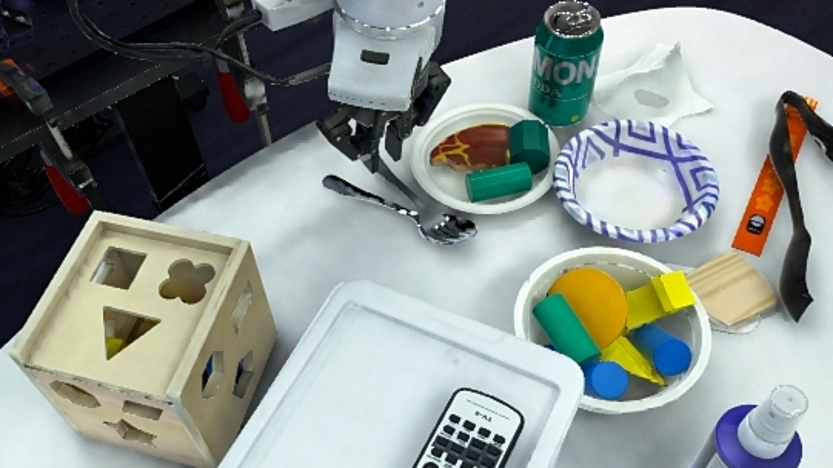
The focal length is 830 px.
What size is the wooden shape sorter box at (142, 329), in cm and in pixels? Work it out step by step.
Actual size ≈ 19.2 cm
Edge pixels: (46, 290), (260, 377)
Apparent size = sqrt((260 - 46)^2 + (377 - 290)^2) = 231 px
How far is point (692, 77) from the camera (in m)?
0.907
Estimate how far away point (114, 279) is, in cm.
72.2
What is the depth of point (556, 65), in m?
0.808
